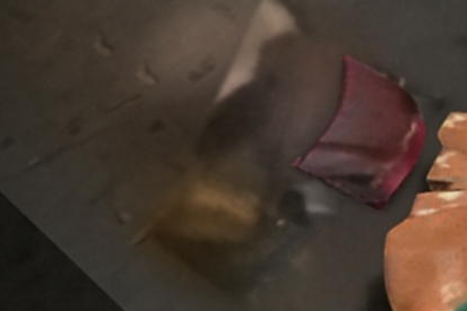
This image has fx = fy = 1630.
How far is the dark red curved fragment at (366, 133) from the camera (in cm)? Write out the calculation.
True size: about 15.9 cm
Endpoints: (339, 189), (393, 81)
Apparent size = sqrt((393 - 339)^2 + (189 - 81)^2) = 121 px
Distance = focal length * true size / apparent size = 1630 * 15.9 / 121 = 214.2 cm
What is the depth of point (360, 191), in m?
1.997
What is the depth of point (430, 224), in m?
1.791
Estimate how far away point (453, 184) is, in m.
1.833
